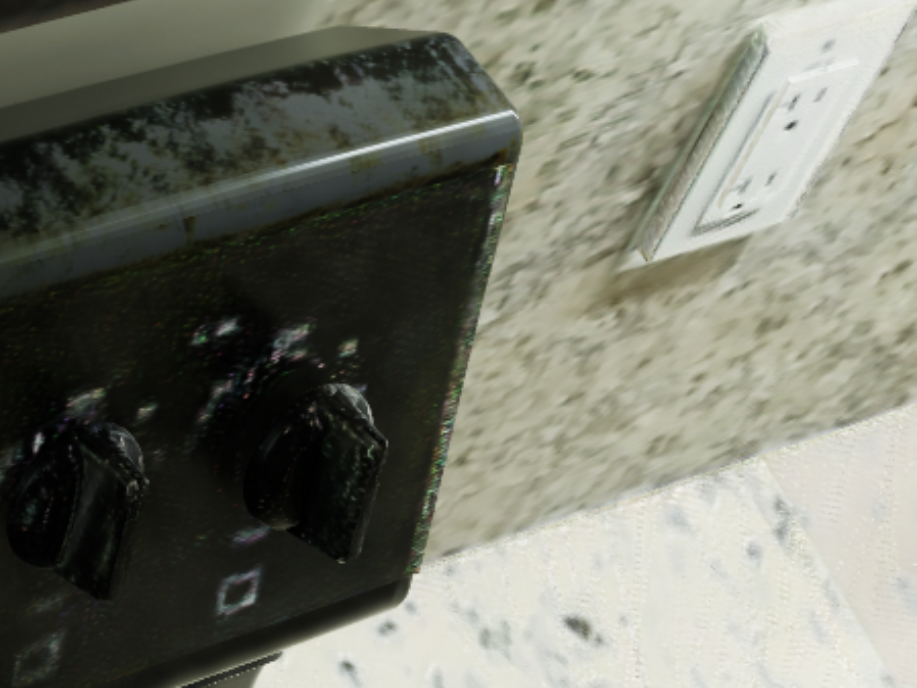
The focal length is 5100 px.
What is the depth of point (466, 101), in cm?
137.8
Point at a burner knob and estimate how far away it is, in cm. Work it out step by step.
Pixel: (56, 523)
Opposite edges: (16, 489), (139, 520)
Apparent size = √((139 − 16)² + (520 − 489)²) = 127 px
True size ≈ 3.3 cm
Depth = focal length × true size / apparent size = 5100 × 3.3 / 127 = 132.5 cm
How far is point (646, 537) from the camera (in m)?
1.817
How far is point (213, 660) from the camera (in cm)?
141.1
